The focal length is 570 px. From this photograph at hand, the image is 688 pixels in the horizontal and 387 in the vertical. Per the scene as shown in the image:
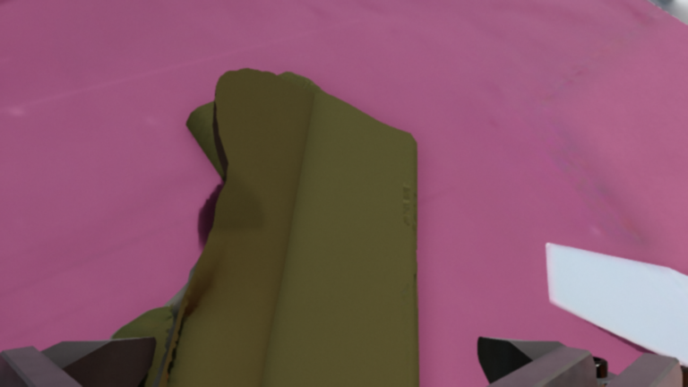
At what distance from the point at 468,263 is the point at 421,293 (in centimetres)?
2.9

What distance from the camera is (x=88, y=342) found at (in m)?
0.138

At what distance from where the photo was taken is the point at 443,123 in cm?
32.6

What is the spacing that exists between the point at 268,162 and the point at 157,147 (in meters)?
0.079

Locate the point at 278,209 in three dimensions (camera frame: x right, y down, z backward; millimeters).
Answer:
(-27, 7, -236)

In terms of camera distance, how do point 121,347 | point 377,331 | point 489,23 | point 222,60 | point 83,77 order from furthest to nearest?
point 489,23 > point 222,60 > point 83,77 > point 377,331 > point 121,347

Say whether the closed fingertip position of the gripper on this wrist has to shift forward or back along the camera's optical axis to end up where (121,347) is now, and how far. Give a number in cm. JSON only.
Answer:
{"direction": "back", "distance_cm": 3.8}

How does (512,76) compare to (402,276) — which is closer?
(402,276)

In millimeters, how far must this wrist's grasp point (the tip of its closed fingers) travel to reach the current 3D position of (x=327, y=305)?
38

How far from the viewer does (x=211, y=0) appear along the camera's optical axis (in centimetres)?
37.4

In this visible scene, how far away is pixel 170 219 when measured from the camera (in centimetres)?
26.0

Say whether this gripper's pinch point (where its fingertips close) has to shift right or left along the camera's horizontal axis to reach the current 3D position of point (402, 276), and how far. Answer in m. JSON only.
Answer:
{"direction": "right", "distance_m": 0.033}

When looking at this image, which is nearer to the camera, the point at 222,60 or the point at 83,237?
the point at 83,237

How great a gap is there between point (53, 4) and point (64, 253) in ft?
0.616

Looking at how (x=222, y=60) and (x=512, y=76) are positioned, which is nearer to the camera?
(x=222, y=60)

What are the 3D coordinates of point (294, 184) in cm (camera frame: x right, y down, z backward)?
(-2.2, -0.4, -25.3)

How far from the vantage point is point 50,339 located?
0.713ft

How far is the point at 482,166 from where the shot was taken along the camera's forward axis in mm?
307

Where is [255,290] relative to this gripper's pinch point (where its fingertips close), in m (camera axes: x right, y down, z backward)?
(-0.024, -0.010, -0.026)

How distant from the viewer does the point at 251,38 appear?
0.354 m

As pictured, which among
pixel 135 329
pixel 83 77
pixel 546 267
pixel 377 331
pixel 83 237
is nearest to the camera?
pixel 135 329

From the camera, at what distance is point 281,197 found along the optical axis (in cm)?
24.1

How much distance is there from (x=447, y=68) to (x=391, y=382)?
217 mm

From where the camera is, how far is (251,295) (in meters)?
0.207

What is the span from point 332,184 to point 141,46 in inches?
6.25

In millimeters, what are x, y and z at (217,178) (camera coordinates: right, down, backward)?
(-62, -7, -278)

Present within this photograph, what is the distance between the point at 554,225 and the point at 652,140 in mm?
106
